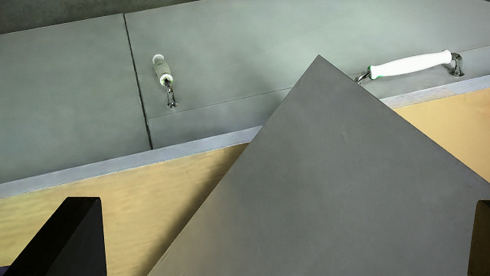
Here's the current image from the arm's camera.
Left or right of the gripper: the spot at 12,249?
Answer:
I'd say left.
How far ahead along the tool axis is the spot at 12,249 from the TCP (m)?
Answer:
Still 0.323 meters.
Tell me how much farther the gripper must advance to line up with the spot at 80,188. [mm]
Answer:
331 millimeters in the pointing direction.
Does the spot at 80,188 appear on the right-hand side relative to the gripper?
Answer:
no
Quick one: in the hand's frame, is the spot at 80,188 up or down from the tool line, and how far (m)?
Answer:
The TCP, moving up or down in the tool frame to center on the spot at 80,188, needs to go 0.130 meters down.
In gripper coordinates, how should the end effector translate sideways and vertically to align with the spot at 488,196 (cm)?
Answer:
The gripper should go 10.2 centimeters right and 4.0 centimeters down.
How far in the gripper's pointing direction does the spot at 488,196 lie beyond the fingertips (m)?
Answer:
About 0.104 meters, forward only.
